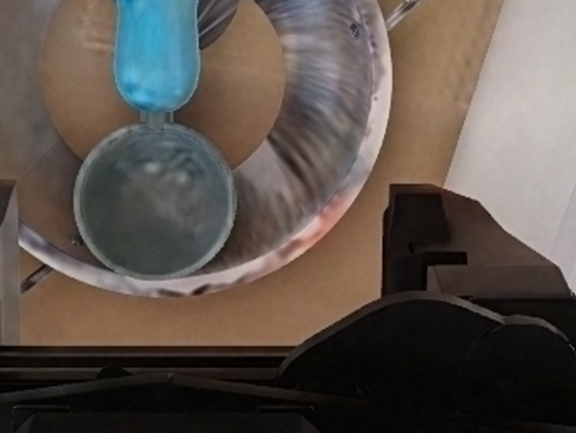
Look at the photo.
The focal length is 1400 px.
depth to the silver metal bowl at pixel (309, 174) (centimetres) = 33
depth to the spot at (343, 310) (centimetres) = 35
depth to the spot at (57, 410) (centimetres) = 13
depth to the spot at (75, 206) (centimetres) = 31
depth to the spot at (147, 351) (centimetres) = 15
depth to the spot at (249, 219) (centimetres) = 33
